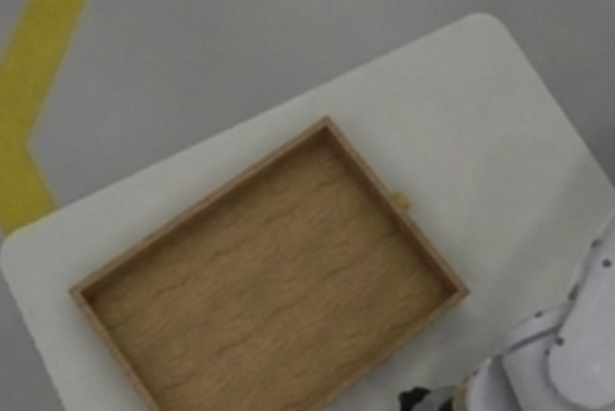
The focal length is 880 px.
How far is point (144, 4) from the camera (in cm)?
165.8
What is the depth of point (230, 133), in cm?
92.0
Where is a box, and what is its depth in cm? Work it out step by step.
Pixel: (299, 239)
Opposite edges: (139, 394), (405, 211)
Size in pixels = √((405 - 139)² + (394 - 211)²) = 323 px
Real size ≈ 30.7 cm
Distance from the camera = focal length × real size / size in pixels = 880 × 30.7 / 323 = 83.6 cm
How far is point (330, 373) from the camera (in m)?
0.842
